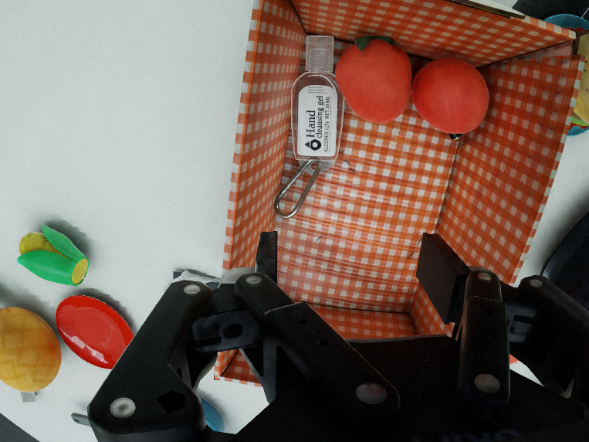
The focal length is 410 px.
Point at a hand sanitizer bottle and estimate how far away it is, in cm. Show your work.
Position in the image: (318, 124)
Edges: (302, 204), (327, 35)
Apparent size = sqrt((327 - 302)**2 + (204 - 35)**2) = 171 px
Actual size ~ 11.8 cm
Distance from the camera = focal length * actual size / apparent size = 410 * 11.8 / 171 = 28.3 cm
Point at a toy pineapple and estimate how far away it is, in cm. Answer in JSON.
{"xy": [22, 335], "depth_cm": 34.4}
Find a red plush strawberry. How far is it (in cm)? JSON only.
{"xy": [371, 90], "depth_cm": 23.1}
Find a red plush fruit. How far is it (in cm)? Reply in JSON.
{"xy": [439, 100], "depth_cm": 22.1}
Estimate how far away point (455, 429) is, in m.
0.07
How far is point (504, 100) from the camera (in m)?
0.23
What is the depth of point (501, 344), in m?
0.08
